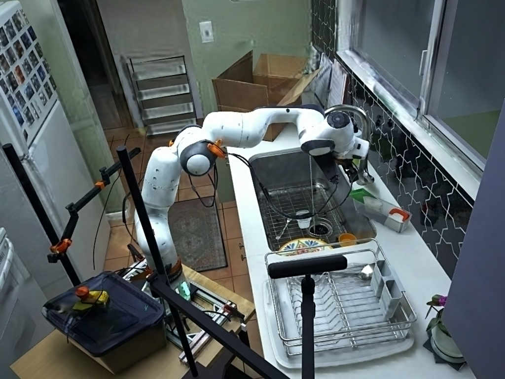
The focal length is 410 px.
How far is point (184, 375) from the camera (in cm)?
138.4
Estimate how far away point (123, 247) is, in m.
2.95
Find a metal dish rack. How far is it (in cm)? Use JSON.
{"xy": [412, 319], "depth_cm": 113.2}
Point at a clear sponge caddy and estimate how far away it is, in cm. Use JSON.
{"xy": [386, 206], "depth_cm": 159.8}
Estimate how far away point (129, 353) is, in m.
1.37
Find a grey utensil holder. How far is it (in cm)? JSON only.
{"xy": [385, 281], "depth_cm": 120.0}
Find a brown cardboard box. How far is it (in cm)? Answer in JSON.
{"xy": [233, 96], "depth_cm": 208.5}
